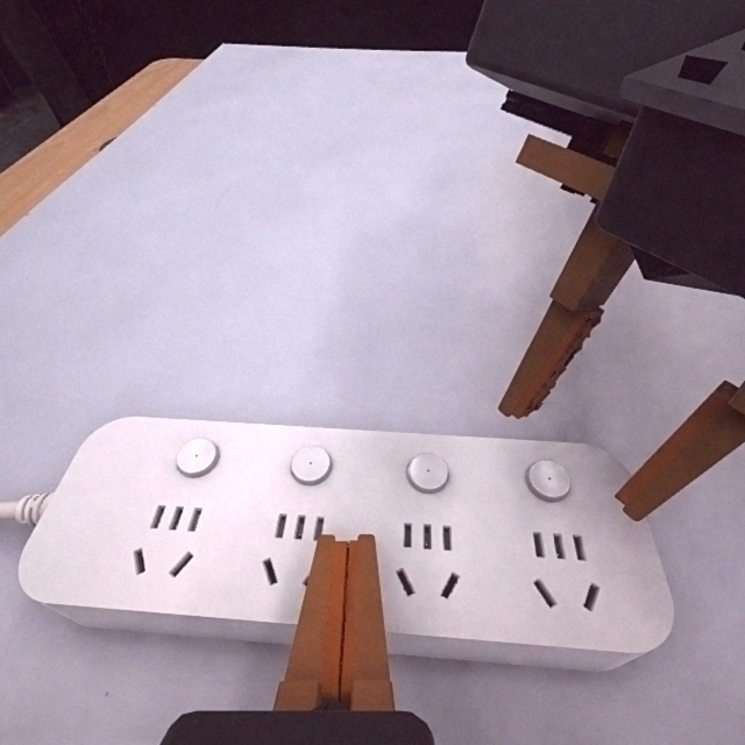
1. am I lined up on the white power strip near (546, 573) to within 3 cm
No.
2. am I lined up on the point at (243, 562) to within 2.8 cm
No.
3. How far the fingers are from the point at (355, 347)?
About 13.6 cm.
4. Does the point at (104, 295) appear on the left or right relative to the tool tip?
Left.
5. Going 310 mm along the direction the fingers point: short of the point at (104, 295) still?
No.
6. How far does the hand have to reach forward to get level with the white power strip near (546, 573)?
About 1.3 cm.
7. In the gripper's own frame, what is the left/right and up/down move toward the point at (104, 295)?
15.4 cm to the left / 1.3 cm up.
